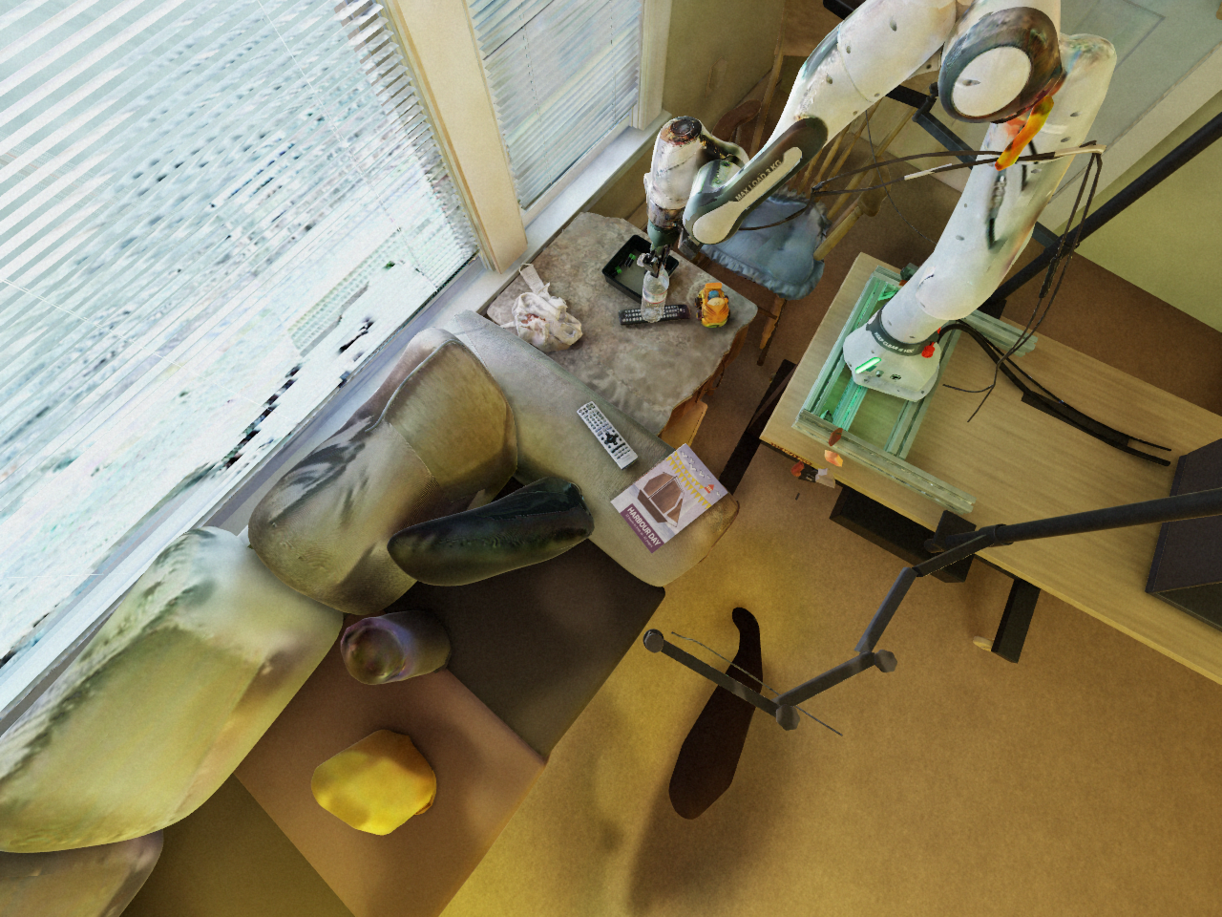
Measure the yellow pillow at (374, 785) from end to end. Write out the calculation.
Physical size: about 19.9 cm
Edges: (350, 746), (399, 826)
Size in the image = sqrt((399 - 350)^2 + (826 - 746)^2) = 94 px
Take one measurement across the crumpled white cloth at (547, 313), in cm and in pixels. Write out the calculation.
Physical size: about 21.3 cm
Edges: (518, 296), (582, 335)
Size in the image = sqrt((582 - 518)^2 + (335 - 296)^2) = 75 px
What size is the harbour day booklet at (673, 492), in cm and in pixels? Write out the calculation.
Physical size: about 23.0 cm
Edges: (631, 527), (706, 467)
Size in the image = sqrt((706 - 631)^2 + (527 - 467)^2) = 96 px
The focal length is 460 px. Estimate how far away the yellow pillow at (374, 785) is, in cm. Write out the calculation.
Distance = focal length * physical size / size in the image = 460 * 19.9 / 94 = 97.4 cm
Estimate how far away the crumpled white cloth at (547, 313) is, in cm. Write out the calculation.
Distance = focal length * physical size / size in the image = 460 * 21.3 / 75 = 130.6 cm
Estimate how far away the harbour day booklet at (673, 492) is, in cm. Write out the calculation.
Distance = focal length * physical size / size in the image = 460 * 23.0 / 96 = 110.2 cm
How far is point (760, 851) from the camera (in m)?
1.483
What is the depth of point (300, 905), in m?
1.089
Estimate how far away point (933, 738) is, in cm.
156.7
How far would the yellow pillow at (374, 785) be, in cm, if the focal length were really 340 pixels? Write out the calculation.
Distance = focal length * physical size / size in the image = 340 * 19.9 / 94 = 72.0 cm
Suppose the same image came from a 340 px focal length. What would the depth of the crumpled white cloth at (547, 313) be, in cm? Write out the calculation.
Distance = focal length * physical size / size in the image = 340 * 21.3 / 75 = 96.6 cm
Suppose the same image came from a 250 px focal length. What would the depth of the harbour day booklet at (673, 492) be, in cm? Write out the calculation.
Distance = focal length * physical size / size in the image = 250 * 23.0 / 96 = 59.9 cm
